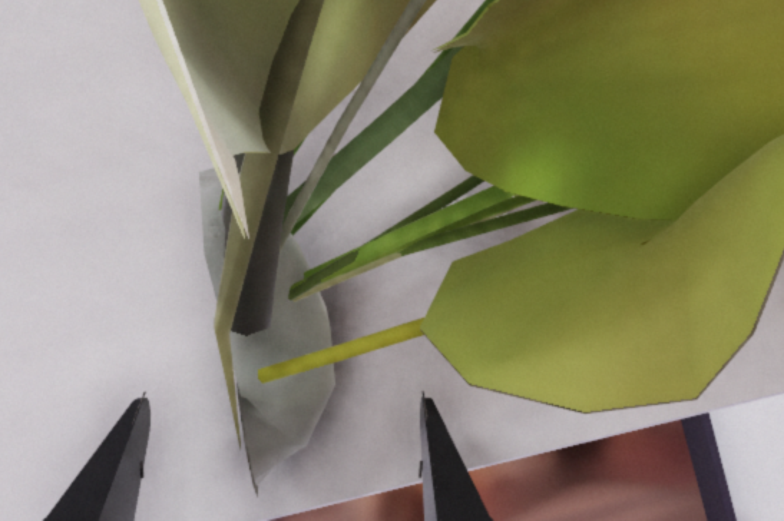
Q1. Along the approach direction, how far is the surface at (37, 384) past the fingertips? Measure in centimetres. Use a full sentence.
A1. The fingertips would draw even with the surface at (37, 384) after a forward move of 1.1 centimeters.

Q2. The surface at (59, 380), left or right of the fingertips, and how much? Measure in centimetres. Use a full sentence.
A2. Relative to the jaws, the side-to-side position of the surface at (59, 380) is 4.2 centimeters to the left.

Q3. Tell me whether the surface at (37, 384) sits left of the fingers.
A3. yes

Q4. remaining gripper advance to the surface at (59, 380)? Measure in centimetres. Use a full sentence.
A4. Projected onto the approach axis, the distance from the fingertips to the surface at (59, 380) comes to 1.2 centimeters.

